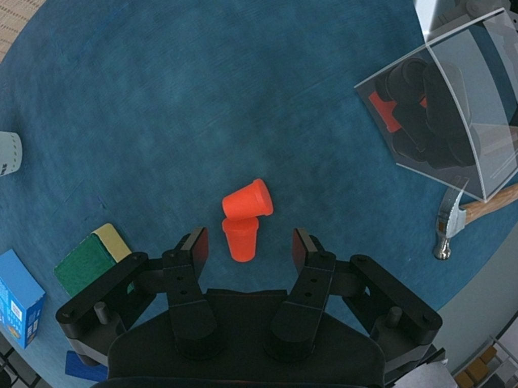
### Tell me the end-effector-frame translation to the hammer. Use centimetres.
right by 21.2 cm; up by 0.0 cm; forward by 3.1 cm

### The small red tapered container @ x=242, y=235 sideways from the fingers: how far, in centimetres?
left by 0.6 cm

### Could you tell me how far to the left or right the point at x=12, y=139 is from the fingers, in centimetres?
left by 29.8 cm

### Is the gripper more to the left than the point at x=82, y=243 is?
no

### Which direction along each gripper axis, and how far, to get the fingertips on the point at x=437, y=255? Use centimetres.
right by 21.5 cm; down by 5.0 cm; forward by 3.8 cm

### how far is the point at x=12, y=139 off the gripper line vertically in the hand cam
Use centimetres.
up by 9.6 cm

